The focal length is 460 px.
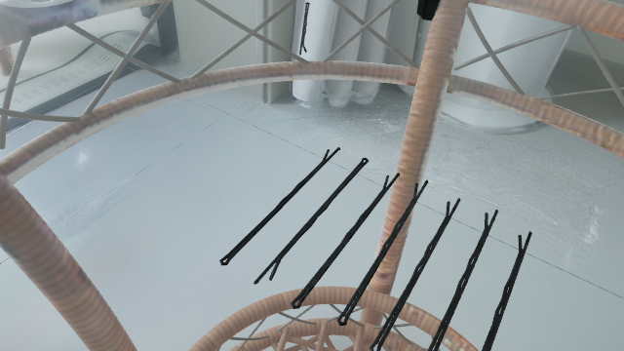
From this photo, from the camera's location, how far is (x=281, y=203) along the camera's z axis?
12.8cm

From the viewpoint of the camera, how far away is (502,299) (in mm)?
109

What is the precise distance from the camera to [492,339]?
0.332ft

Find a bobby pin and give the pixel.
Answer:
[304,292]

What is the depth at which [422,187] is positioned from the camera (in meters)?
0.14

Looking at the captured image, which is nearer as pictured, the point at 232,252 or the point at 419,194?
the point at 232,252

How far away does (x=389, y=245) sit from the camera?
0.391 ft

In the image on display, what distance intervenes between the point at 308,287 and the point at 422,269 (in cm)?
2.9

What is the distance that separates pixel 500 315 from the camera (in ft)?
0.35

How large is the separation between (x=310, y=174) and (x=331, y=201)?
1.3 cm

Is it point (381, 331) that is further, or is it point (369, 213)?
point (369, 213)

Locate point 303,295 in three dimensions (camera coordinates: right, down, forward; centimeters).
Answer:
(-0.2, 2.8, 10.6)

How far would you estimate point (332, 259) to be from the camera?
115mm

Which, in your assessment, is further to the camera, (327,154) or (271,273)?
(327,154)

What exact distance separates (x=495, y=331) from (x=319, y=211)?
5.2cm

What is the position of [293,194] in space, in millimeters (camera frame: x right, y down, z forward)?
(-5, 5, 131)

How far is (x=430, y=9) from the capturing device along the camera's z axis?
0.12 metres
